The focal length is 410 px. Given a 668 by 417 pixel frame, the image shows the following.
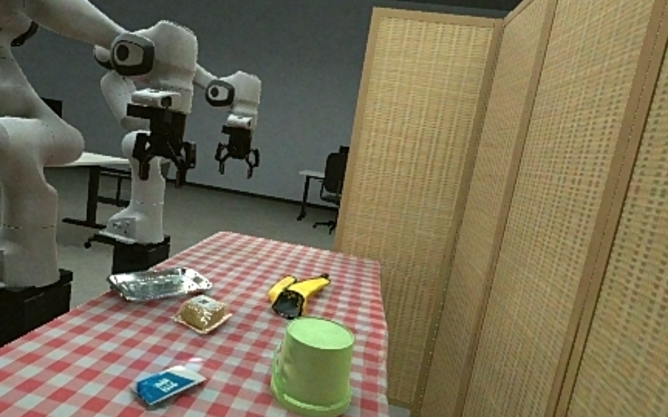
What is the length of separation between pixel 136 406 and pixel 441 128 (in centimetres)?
147.8

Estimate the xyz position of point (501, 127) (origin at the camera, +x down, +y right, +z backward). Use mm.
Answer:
(-277, 559, -1440)

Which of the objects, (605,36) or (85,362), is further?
(605,36)

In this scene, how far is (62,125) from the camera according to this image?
923mm

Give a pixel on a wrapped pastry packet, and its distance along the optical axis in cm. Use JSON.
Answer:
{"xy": [192, 314], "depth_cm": 88.8}

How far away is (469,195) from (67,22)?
1462 mm

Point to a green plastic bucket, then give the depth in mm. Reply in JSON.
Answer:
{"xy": [300, 363], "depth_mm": 682}

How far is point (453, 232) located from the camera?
1.778 m

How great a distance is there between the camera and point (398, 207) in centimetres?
178.4

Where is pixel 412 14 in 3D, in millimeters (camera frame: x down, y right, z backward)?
(-780, 305, -1661)

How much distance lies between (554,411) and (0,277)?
1.195 meters

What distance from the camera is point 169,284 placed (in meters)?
1.099

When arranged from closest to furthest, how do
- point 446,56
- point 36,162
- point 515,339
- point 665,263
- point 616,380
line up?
point 665,263 < point 616,380 < point 36,162 < point 515,339 < point 446,56

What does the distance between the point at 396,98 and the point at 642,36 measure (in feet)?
3.320

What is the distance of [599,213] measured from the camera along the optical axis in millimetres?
784

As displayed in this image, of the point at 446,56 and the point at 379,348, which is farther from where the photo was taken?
the point at 446,56

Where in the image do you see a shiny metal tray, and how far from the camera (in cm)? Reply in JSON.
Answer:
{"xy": [177, 277], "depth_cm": 116.4}

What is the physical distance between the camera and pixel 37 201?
34.30 inches

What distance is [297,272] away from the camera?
1.421 metres

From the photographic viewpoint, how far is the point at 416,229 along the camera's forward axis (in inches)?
70.56
